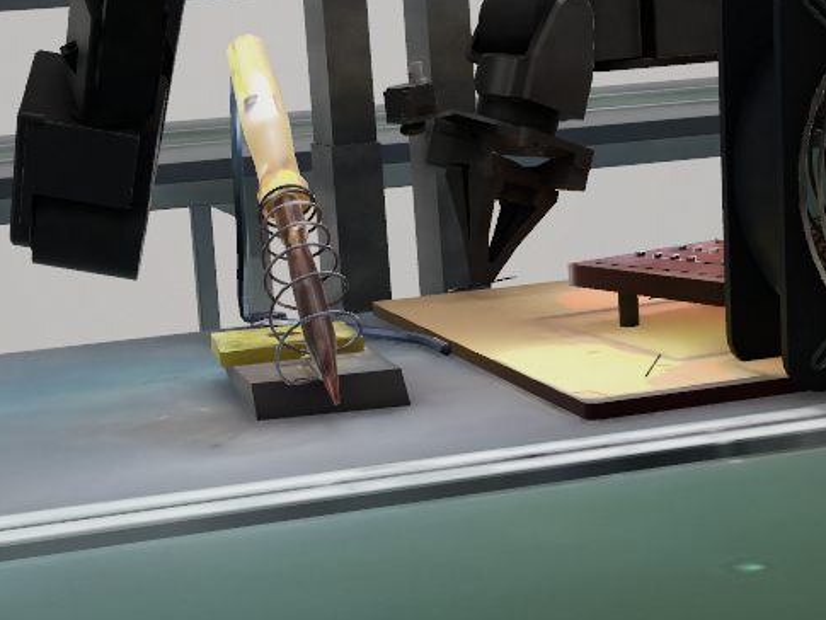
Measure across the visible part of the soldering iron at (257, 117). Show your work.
Physical size ≈ 2.6 cm
Edges: (242, 122), (285, 109)
Size in pixels = sqrt((285 - 242)^2 + (122 - 109)^2) = 45 px
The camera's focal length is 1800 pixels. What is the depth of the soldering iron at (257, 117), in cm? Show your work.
Distance from the camera = focal length * physical size / size in pixels = 1800 * 2.6 / 45 = 104.0 cm
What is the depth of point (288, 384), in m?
0.906
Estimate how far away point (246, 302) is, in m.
1.199
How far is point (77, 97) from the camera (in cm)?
134.2
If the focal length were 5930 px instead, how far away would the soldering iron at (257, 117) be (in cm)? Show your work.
Distance from the camera = focal length * physical size / size in pixels = 5930 * 2.6 / 45 = 342.6 cm
